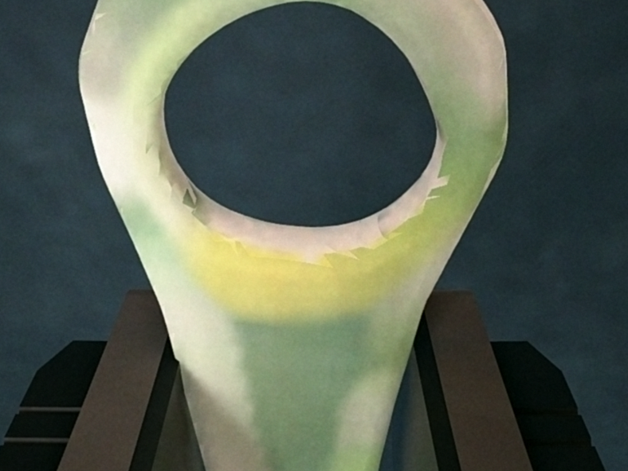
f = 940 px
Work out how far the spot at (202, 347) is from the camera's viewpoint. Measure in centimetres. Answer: 7.6cm.
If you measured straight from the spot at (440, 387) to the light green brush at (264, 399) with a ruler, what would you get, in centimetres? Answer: 1.5cm.
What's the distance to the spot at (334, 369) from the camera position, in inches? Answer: 3.0in.
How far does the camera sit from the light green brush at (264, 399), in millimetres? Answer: 79mm.
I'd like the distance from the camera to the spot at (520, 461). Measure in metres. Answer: 0.066m.
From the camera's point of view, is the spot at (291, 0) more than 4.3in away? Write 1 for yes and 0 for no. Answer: 0
